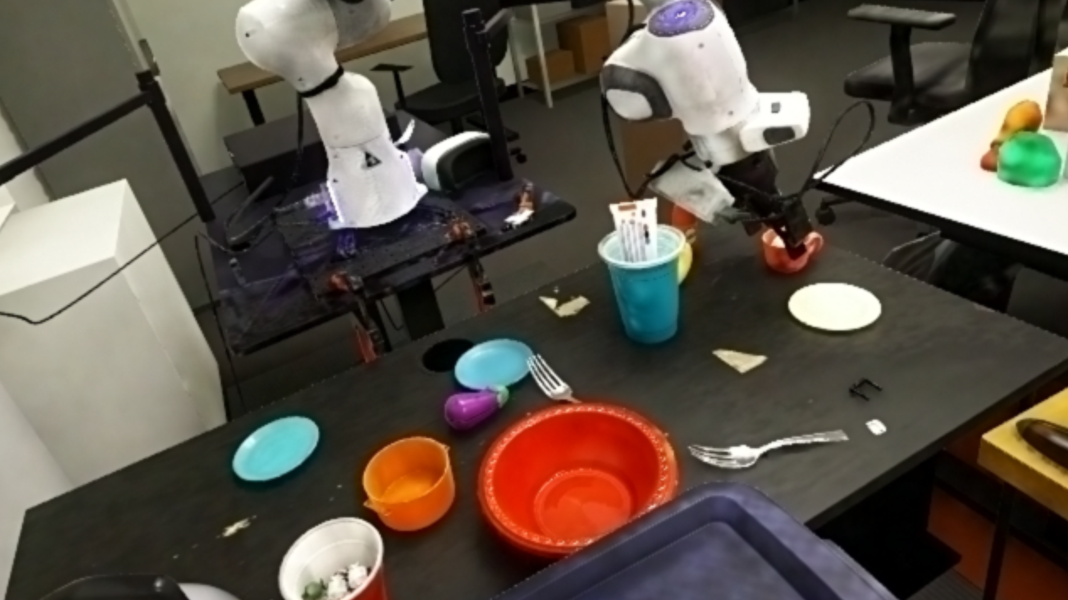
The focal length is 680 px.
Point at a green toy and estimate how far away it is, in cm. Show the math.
Location: (1026, 155)
Opposite edges: (1030, 131), (1030, 187)
Size in pixels = 187 − 131 = 56 px
Real size ≈ 9.1 cm
Depth = focal length × real size ÷ size in pixels = 680 × 9.1 ÷ 56 = 110.5 cm
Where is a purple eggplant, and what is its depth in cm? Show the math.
Location: (492, 396)
Opposite edges: (445, 416), (506, 400)
Size in pixels = √((506 − 445)² + (416 − 400)²) = 63 px
Real size ≈ 7.1 cm
Depth = focal length × real size ÷ size in pixels = 680 × 7.1 ÷ 63 = 76.6 cm
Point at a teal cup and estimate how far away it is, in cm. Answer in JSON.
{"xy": [654, 312], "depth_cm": 79.3}
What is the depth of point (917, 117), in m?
2.03
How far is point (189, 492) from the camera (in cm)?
75.9
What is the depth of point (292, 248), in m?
1.25
